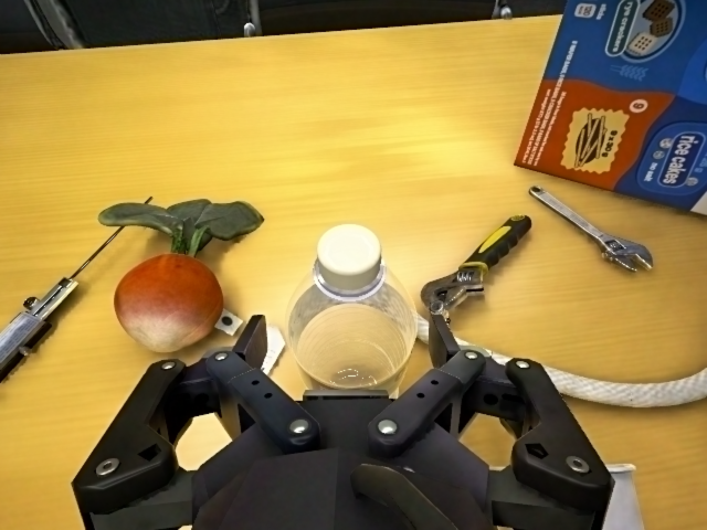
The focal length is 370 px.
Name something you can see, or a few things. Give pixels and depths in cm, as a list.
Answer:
- red radish (185, 311): 29.2 cm
- white flexible tube (673, 391): 28.6 cm

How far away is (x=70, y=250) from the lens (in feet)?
1.300

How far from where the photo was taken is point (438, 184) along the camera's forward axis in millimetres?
454

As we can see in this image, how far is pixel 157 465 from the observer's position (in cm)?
9.9

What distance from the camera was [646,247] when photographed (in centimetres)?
39.3

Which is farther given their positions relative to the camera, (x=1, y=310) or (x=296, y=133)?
(x=296, y=133)

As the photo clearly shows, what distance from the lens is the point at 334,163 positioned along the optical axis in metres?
0.480

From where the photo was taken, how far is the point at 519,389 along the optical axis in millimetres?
133

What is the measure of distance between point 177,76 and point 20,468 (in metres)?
0.584

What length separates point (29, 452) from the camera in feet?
0.916

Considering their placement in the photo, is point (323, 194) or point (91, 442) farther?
point (323, 194)

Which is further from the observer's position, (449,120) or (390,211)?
(449,120)

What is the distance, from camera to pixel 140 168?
1.564 feet

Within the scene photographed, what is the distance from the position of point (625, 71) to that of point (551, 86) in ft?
0.206

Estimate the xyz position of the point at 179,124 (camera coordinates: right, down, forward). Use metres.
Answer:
(-0.254, -0.206, 0.536)

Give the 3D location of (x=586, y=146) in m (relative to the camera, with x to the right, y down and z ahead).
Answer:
(0.264, -0.135, 0.417)

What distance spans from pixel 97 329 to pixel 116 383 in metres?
0.062

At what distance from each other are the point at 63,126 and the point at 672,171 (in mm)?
784
